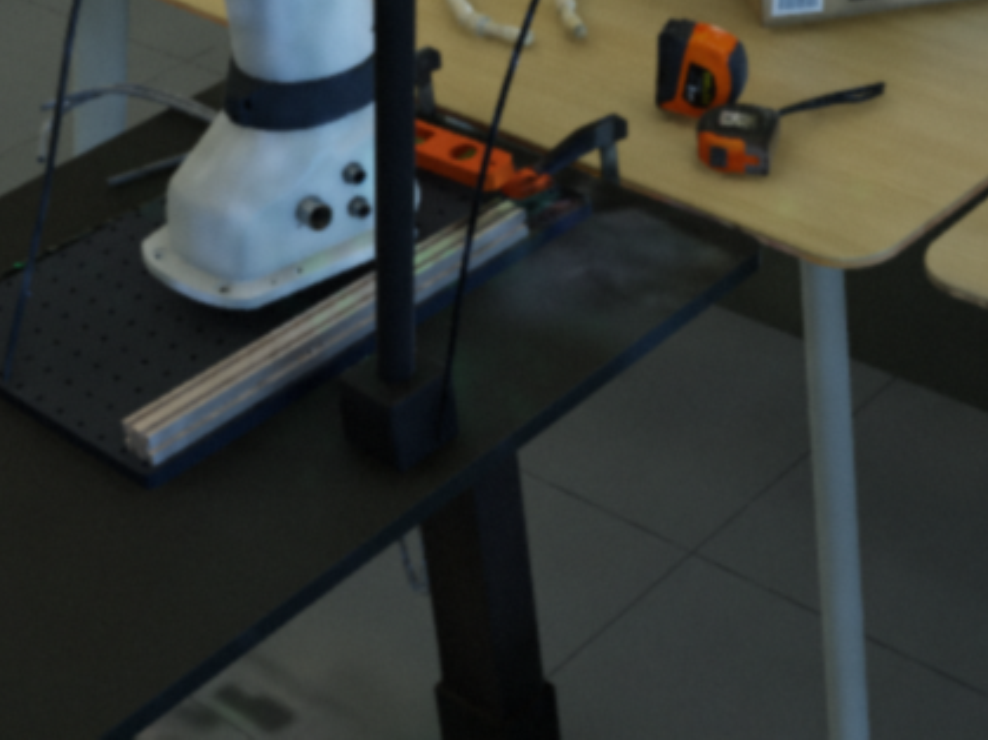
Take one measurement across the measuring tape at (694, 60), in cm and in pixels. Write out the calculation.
Actual span ≈ 8.1 cm
Edge pixels: (658, 66), (747, 71)
Span in the image = √((747 − 658)² + (71 − 66)²) = 89 px
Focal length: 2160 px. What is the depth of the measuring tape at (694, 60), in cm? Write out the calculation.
Distance = focal length × actual span / span in the image = 2160 × 8.1 / 89 = 196.6 cm
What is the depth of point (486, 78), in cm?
204.4
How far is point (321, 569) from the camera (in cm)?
140.6
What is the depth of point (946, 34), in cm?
205.9
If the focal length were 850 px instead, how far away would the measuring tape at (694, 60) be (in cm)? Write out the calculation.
Distance = focal length × actual span / span in the image = 850 × 8.1 / 89 = 77.4 cm
